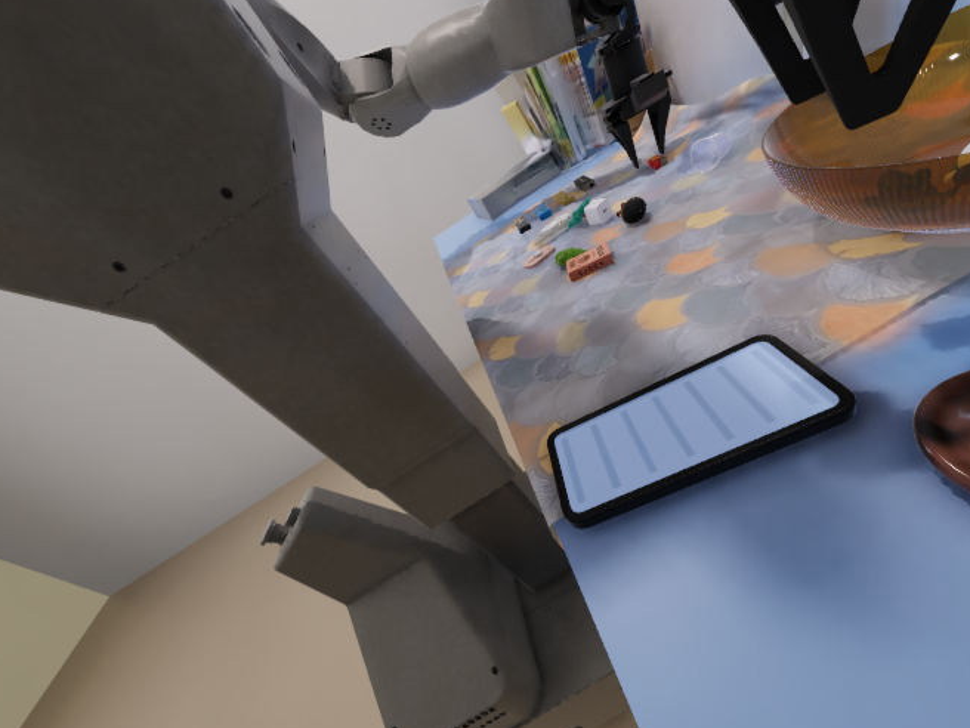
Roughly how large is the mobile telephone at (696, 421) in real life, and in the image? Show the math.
True span: about 16.6 cm
Edge pixels: (554, 480), (823, 370)
Span in the image = sqrt((823 - 554)^2 + (480 - 370)^2) = 291 px
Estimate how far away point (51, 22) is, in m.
0.230
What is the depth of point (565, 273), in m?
0.496
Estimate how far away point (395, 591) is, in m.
0.632
